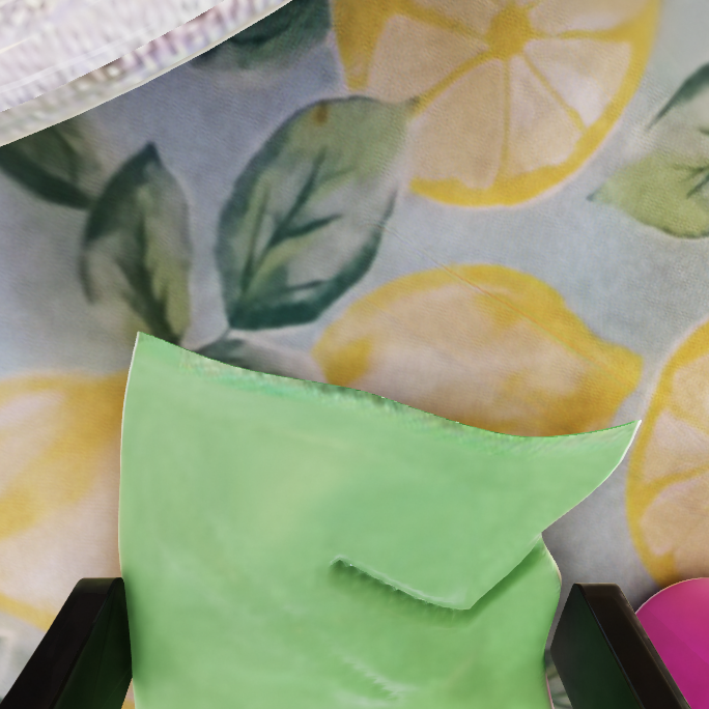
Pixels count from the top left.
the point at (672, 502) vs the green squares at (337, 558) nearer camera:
The green squares at (337, 558).
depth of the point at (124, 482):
7.8 cm.
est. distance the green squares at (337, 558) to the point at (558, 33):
11.8 cm.
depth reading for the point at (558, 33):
10.2 cm.
